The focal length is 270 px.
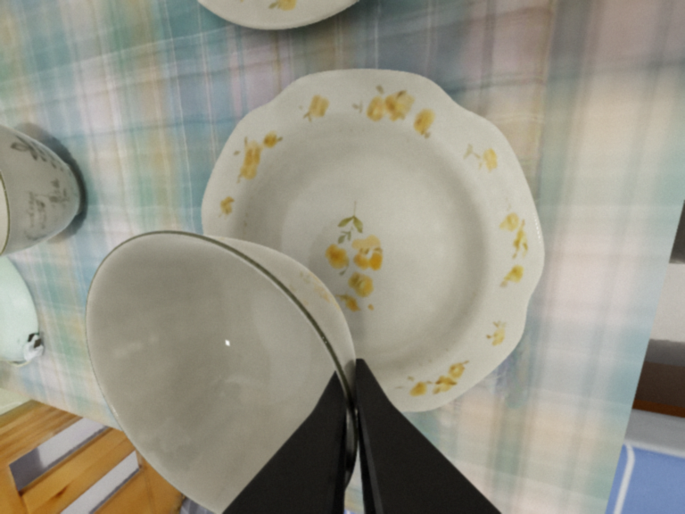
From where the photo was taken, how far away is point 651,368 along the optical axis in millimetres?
601

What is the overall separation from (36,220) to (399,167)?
31.4 cm

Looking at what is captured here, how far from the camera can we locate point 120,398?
13.4cm

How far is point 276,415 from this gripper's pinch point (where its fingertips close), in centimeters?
7.6

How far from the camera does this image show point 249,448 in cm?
14.4

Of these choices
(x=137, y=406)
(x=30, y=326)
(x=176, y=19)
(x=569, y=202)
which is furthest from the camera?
(x=30, y=326)

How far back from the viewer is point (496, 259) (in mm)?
147

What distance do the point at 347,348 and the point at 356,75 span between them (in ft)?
0.46

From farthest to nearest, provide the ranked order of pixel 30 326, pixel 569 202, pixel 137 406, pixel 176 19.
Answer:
1. pixel 30 326
2. pixel 176 19
3. pixel 569 202
4. pixel 137 406

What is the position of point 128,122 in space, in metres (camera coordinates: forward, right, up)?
(0.252, -0.199, 0.125)

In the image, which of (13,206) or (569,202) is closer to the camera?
(569,202)

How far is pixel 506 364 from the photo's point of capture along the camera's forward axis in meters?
0.19

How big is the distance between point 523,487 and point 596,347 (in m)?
0.12

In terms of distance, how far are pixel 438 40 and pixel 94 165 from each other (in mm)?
334

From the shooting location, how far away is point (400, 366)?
0.613ft

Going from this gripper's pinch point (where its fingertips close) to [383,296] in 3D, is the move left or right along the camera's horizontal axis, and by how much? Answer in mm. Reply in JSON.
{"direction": "right", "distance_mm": 27}

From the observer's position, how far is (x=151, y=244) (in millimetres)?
102

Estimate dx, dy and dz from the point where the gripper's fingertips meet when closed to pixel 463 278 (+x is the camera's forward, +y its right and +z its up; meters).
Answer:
(0.062, 0.073, 0.033)

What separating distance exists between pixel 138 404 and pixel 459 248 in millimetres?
198

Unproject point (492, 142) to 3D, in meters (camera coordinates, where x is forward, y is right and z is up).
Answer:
(0.133, 0.074, 0.056)

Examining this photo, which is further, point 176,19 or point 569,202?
point 176,19

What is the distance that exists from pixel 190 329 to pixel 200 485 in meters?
0.08

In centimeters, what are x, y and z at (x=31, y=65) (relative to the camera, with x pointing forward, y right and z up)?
(27.7, -31.8, 19.6)

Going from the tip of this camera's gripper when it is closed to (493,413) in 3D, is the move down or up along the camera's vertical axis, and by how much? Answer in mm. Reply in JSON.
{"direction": "down", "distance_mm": 68}

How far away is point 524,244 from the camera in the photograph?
13.8cm

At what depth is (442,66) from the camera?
0.539 ft

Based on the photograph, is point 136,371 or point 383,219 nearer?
point 136,371
